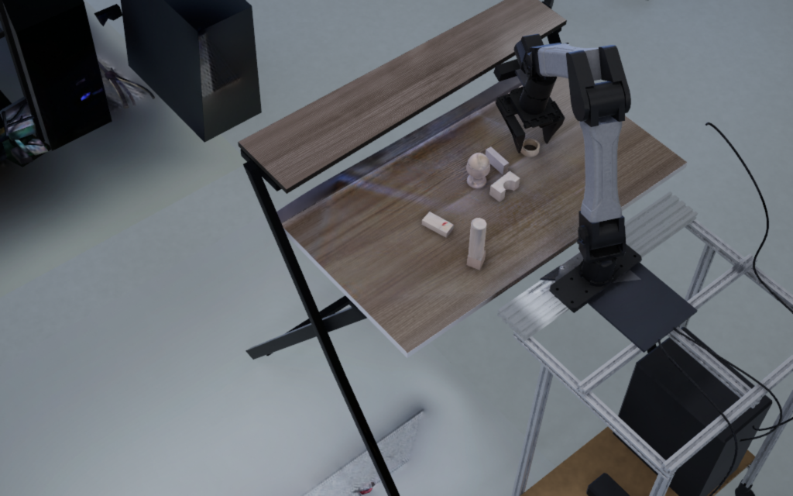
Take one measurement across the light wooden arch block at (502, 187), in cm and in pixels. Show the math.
Actual size ≈ 6.8 cm
Edges: (491, 196), (517, 176)
Size in the image = √((517 - 491)² + (196 - 176)²) = 33 px
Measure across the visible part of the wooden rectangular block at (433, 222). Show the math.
Actual size ≈ 6.3 cm
Edges: (424, 217), (450, 231)
Size in the image = √((450 - 424)² + (231 - 217)²) = 30 px
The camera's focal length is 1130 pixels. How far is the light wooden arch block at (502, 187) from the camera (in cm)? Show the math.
Depth = focal length × actual size / size in the image = 1130 × 6.8 / 33 = 232.8 cm
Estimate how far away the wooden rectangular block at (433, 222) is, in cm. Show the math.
Depth = focal length × actual size / size in the image = 1130 × 6.3 / 30 = 237.3 cm
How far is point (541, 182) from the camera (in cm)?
240.9
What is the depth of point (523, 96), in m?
2.344
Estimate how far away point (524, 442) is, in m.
2.384
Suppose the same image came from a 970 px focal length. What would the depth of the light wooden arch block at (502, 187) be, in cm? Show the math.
Depth = focal length × actual size / size in the image = 970 × 6.8 / 33 = 199.9 cm
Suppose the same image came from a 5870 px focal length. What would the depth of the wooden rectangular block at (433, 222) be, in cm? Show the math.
Depth = focal length × actual size / size in the image = 5870 × 6.3 / 30 = 1232.7 cm
